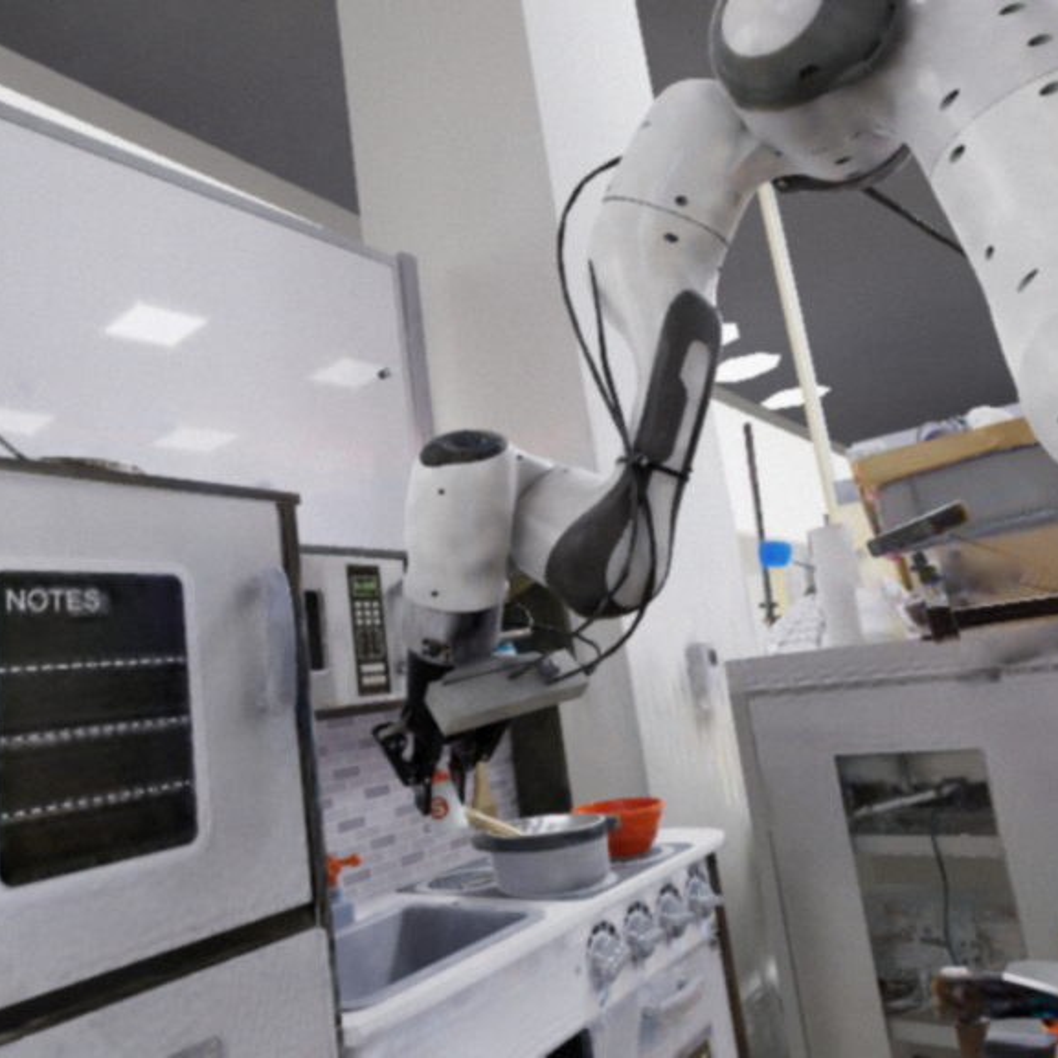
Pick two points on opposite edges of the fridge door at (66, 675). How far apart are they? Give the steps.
Real size ≈ 27.6 cm
Edges: (63, 986), (68, 479)
Size in pixels = √((68 − 63)² + (986 − 479)²) = 507 px
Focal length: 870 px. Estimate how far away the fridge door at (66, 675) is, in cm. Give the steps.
Distance = focal length × real size ÷ size in pixels = 870 × 27.6 ÷ 507 = 47.4 cm
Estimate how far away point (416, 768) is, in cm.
78.2
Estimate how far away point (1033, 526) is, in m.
1.157
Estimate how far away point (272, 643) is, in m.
0.570
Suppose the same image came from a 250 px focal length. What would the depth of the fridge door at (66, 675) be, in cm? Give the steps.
Distance = focal length × real size ÷ size in pixels = 250 × 27.6 ÷ 507 = 13.6 cm
